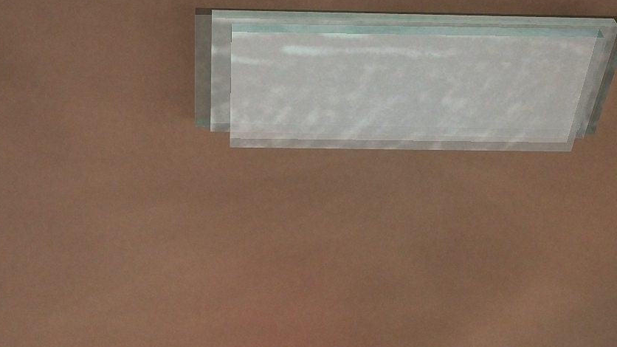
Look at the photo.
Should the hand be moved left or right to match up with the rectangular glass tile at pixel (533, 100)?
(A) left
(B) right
B
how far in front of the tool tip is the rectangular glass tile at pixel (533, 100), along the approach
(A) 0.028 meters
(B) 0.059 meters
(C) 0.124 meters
B
